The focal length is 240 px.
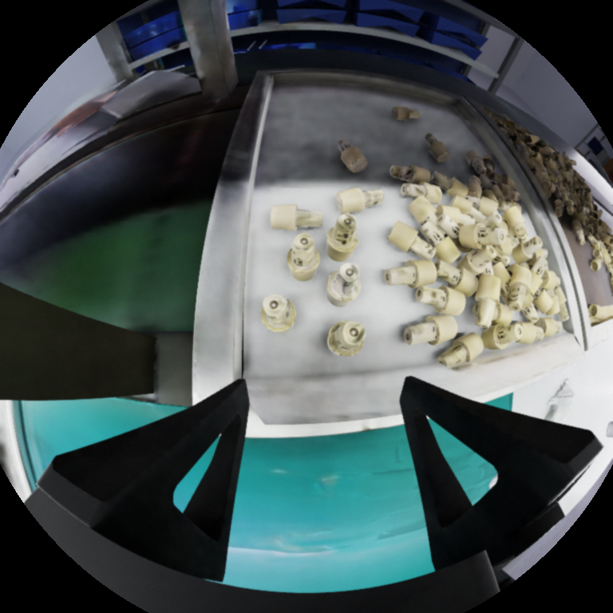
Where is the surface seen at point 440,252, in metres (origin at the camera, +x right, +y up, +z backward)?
(0.110, 0.044, -0.169)

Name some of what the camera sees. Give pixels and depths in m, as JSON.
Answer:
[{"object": "beige component", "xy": [487, 282], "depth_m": 0.144}]

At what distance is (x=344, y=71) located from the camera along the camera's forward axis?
265 mm

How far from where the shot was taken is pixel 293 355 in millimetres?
159

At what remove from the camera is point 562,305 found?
15.9 centimetres

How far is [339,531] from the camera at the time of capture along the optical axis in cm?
12.9

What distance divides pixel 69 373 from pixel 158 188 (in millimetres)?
248

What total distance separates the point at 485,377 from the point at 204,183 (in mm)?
327

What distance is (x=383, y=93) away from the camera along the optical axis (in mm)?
274

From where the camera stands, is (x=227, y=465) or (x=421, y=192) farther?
(x=421, y=192)

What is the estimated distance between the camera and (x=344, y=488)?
0.460 ft

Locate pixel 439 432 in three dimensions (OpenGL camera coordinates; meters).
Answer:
(0.106, -0.100, -0.150)

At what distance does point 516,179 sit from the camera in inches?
8.44

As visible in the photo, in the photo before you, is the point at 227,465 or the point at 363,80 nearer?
the point at 227,465

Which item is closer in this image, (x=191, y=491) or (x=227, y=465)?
(x=227, y=465)

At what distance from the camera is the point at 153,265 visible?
0.201m

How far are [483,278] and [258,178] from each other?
217 millimetres

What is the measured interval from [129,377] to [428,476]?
177mm
